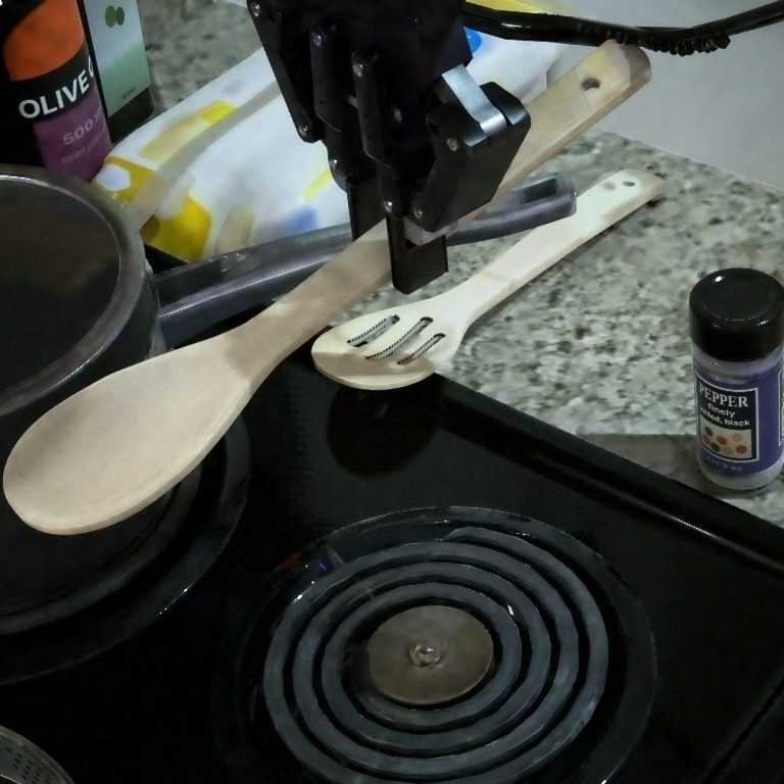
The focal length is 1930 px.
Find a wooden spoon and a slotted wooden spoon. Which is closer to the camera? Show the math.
Wooden spoon: pixel (111, 474), depth ≈ 68.3 cm
Slotted wooden spoon: pixel (331, 360), depth ≈ 91.8 cm
Comparison: 68.3 < 91.8
Answer: wooden spoon
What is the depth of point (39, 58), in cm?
106.5
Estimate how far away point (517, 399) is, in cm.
100.5
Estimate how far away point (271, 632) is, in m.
0.84
